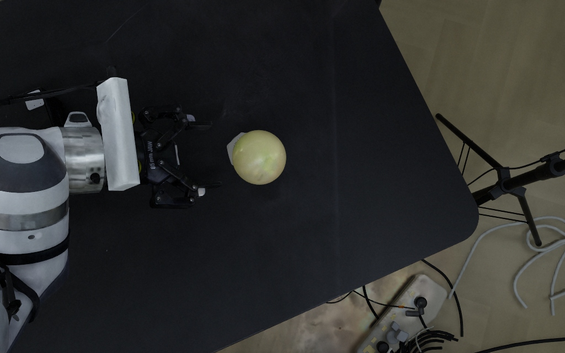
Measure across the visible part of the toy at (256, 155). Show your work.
Actual size ≈ 7.1 cm
Opposite edges: (235, 169), (281, 141)
Apparent size = √((281 − 235)² + (169 − 141)²) = 54 px
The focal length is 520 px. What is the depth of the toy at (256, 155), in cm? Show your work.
Distance from the camera = focal length × actual size / apparent size = 520 × 7.1 / 54 = 68.4 cm
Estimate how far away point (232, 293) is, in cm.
81.2
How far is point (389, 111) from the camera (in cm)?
86.2
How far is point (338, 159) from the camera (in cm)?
84.8
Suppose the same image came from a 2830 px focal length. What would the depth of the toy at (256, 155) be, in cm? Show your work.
Distance from the camera = focal length × actual size / apparent size = 2830 × 7.1 / 54 = 372.1 cm
